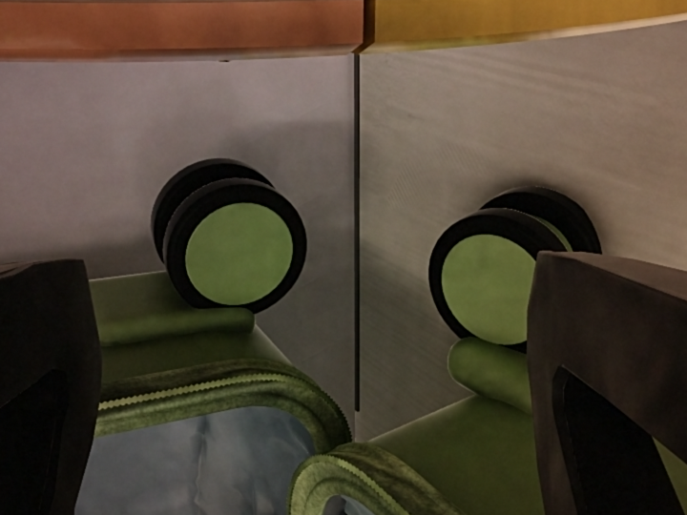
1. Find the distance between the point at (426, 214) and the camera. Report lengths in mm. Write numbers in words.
three hundred ninety-five millimetres
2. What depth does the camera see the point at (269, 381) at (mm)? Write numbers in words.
three hundred six millimetres
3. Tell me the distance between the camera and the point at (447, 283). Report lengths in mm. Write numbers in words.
three hundred sixteen millimetres
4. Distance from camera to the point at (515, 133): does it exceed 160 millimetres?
yes
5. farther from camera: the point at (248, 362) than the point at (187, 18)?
yes
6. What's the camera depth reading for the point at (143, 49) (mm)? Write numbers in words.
ninety-five millimetres
